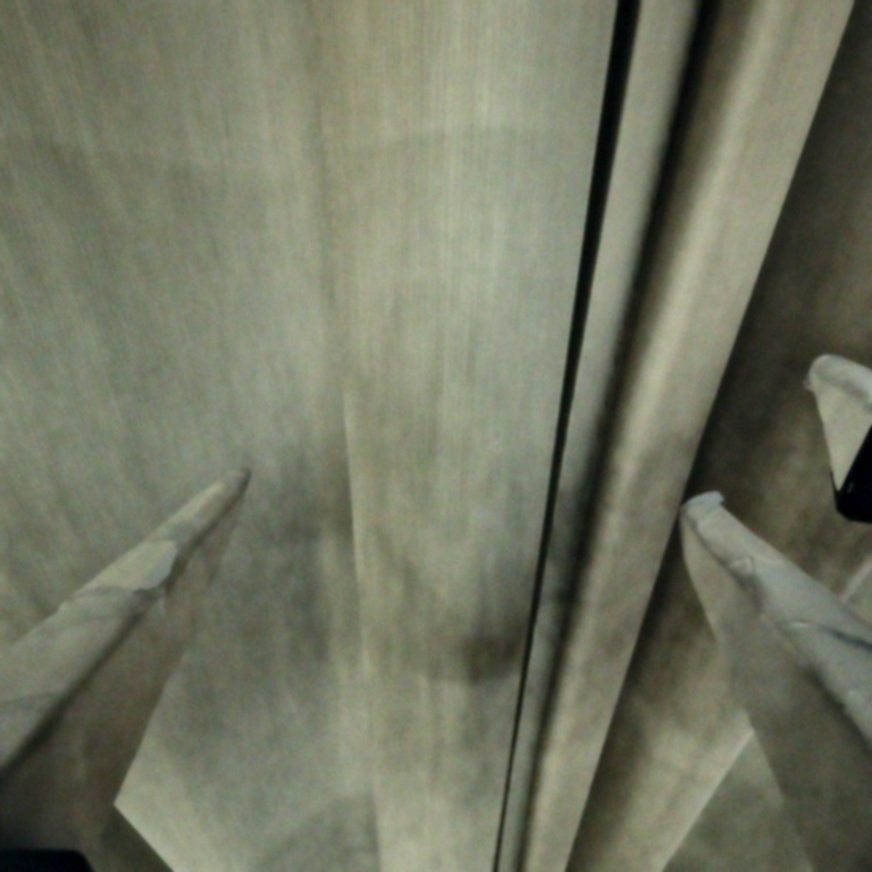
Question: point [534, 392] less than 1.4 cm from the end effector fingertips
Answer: nope

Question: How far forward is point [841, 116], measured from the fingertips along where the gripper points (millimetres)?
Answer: 102 mm

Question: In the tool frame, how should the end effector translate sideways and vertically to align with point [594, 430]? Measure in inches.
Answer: right: 2.3 in; down: 1.0 in

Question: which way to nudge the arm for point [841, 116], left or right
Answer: right

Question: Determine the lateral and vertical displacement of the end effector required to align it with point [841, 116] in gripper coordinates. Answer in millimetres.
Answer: right: 133 mm; up: 81 mm

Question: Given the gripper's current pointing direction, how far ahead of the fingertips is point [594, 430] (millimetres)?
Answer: 75 mm

